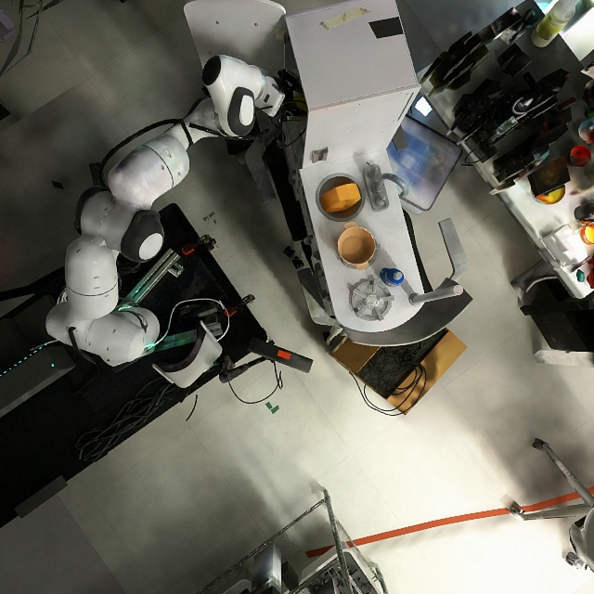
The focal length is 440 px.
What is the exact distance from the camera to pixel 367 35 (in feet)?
3.594

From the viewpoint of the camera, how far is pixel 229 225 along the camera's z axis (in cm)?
232.2

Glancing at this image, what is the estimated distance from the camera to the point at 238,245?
91.32 inches

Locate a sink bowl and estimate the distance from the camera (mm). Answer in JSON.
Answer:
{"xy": [342, 217], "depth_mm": 1487}

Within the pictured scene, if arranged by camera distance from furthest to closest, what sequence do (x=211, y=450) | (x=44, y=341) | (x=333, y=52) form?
(x=211, y=450) > (x=44, y=341) > (x=333, y=52)

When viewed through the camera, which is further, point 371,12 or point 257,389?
point 257,389

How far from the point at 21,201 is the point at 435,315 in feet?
6.980

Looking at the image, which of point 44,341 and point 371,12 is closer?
point 371,12

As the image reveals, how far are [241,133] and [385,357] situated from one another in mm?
1282

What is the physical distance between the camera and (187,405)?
227.4 centimetres

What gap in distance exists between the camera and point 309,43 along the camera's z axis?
3.579 ft

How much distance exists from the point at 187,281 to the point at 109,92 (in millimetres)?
1428

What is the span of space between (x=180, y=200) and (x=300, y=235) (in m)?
0.790

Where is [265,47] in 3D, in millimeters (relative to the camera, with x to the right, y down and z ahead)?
(-87, -698, 1231)

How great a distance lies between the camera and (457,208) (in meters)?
2.377

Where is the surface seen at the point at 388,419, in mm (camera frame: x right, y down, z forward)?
(482, 643, 2314)

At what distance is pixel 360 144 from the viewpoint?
53.93 inches

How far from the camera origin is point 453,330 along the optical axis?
92.44 inches
